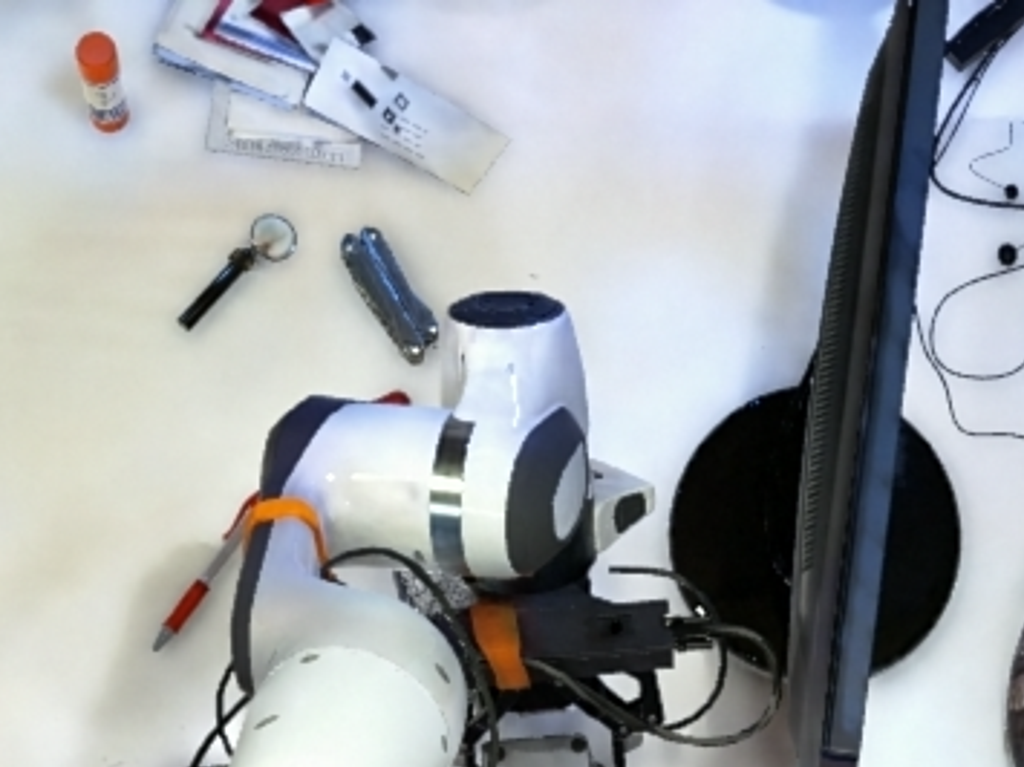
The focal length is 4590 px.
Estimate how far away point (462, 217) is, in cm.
308.7
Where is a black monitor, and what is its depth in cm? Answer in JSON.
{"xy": [869, 506], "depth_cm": 257.1}
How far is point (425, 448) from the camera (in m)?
2.62
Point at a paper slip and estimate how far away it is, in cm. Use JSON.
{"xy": [252, 116], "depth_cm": 310.4}
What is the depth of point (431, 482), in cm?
260.8
